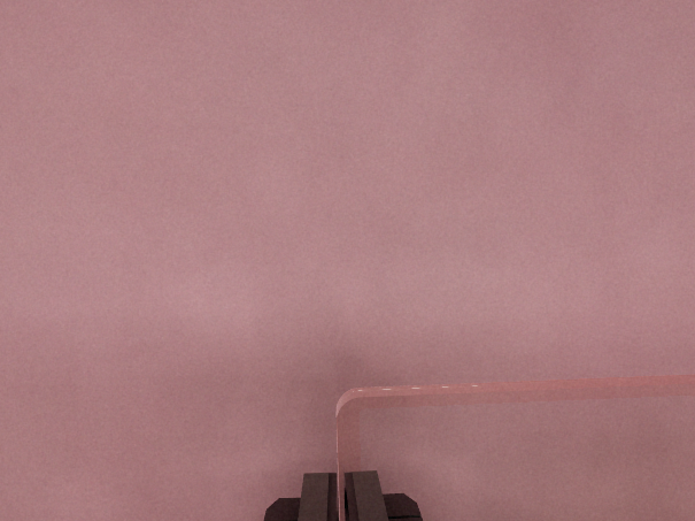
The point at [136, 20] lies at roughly 0.16 m from the camera.
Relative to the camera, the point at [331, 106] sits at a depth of 0.16 m.
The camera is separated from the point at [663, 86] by 0.16 m.
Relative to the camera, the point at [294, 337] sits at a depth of 0.16 m.
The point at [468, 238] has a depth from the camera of 0.16 m.
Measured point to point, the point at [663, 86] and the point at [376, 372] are 0.09 m apart.
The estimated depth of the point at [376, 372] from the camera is 0.17 m.
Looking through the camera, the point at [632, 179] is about 0.16 m away.
